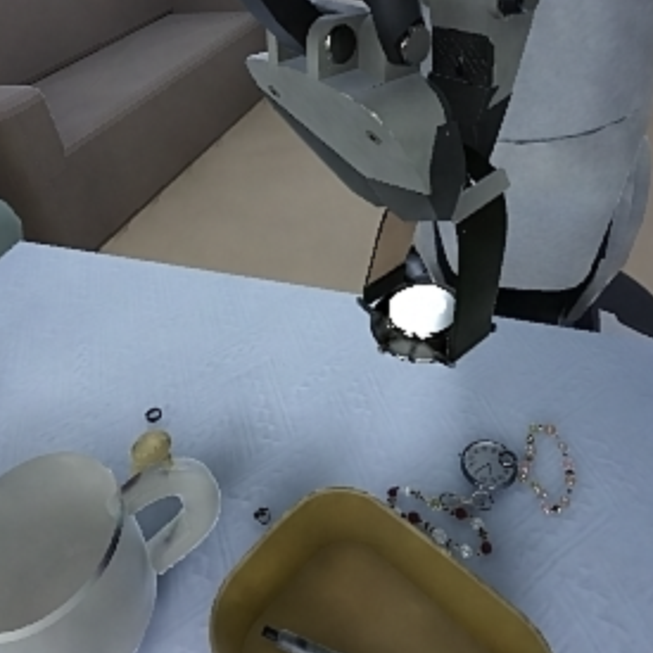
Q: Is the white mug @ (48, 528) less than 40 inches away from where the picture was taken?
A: yep
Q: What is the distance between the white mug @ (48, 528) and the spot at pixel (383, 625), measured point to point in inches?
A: Around 9.0 inches, point to point.
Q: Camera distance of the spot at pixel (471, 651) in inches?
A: The depth is 14.4 inches.
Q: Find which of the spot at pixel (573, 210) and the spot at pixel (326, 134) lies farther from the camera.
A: That would be the spot at pixel (573, 210).
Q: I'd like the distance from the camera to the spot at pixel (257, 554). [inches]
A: Close to 14.5 inches.
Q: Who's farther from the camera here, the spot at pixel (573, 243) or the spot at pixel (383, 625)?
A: The spot at pixel (573, 243) is more distant.
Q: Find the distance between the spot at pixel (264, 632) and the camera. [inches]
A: Its depth is about 14.8 inches.
